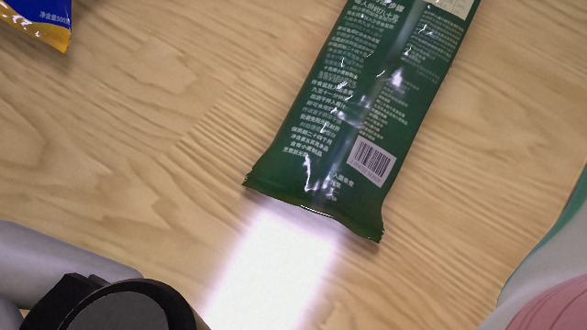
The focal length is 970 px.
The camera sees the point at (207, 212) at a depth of 62.4 centimetres.
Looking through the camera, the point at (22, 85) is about 64.4 centimetres away.
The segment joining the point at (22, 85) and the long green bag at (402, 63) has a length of 25.4 centimetres.
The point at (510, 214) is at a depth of 64.2 centimetres.
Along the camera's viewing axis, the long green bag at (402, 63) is 65.1 centimetres out.
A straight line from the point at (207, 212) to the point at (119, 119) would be 8.7 centimetres long.
